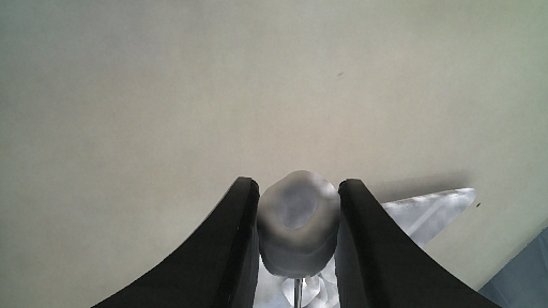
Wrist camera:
How much distance lies between the white hollow cylinder near column 309, row 228 and pixel column 99, row 78, point to point in cm? Answer: 8.4 centimetres.
Please report how much more distance separates the camera from pixel column 0, row 294 than from the white hollow cylinder near column 309, row 228. Measure in cm. Answer: 12.2 centimetres.
Could you estimate how far pixel column 121, row 3 is from the camera in cm? Answer: 13.0 centimetres.
Distance of pixel column 121, row 3 relative to pixel column 82, row 183 in cm? Answer: 7.9 centimetres.
What's the depth of pixel column 182, row 10 in this frame in cm? Answer: 14.0 centimetres.
How far off is pixel column 99, row 78 from whoever took this picture in cm? Answer: 14.7 centimetres.
Can you tell how far pixel column 82, row 183 is from the camera in cm? Answer: 18.3 centimetres.
Of pixel column 119, row 121 and pixel column 173, row 281, which sits deeper in the scene? Answer: Pixel column 119, row 121.
